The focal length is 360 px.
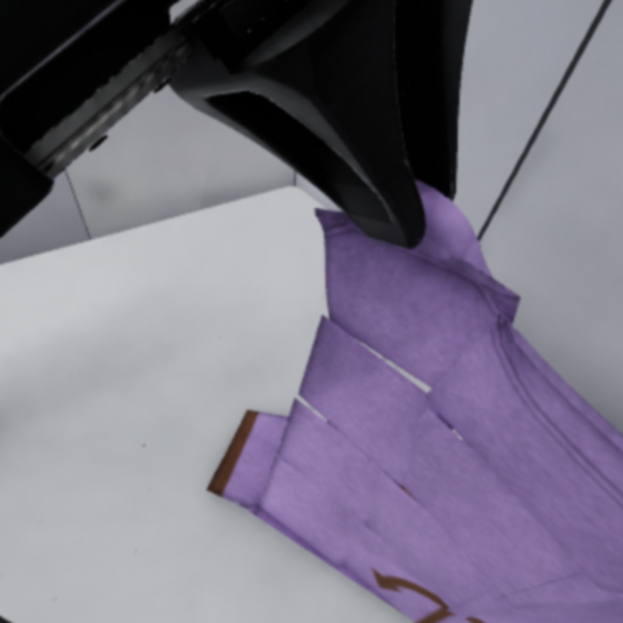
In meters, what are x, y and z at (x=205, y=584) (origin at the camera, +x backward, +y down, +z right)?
(-0.325, 0.217, -0.085)

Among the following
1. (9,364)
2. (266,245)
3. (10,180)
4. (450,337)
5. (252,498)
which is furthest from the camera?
(266,245)

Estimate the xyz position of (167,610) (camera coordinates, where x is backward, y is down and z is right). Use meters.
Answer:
(-0.312, 0.227, -0.110)

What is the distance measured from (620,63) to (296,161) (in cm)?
42.7

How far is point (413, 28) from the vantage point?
0.226ft

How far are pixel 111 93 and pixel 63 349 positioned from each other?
1.568 ft

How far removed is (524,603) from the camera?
0.18 m

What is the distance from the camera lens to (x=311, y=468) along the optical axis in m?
0.27

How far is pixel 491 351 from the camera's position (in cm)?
12.2

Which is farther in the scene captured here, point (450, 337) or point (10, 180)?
point (450, 337)

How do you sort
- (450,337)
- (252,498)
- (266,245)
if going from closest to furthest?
(450,337) → (252,498) → (266,245)

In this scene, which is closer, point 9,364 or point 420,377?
point 420,377

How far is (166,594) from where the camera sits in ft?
1.04

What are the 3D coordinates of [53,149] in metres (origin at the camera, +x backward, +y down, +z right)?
(-0.053, -0.025, -0.039)

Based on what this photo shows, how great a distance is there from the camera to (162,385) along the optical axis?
432mm

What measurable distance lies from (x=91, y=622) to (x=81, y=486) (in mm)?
102

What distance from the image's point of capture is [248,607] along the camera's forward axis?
0.32 m

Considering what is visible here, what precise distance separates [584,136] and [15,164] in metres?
0.50

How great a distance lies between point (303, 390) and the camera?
0.776ft

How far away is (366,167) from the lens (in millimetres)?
75

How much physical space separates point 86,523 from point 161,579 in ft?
0.27

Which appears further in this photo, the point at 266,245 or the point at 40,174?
the point at 266,245

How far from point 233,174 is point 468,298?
25.18 inches
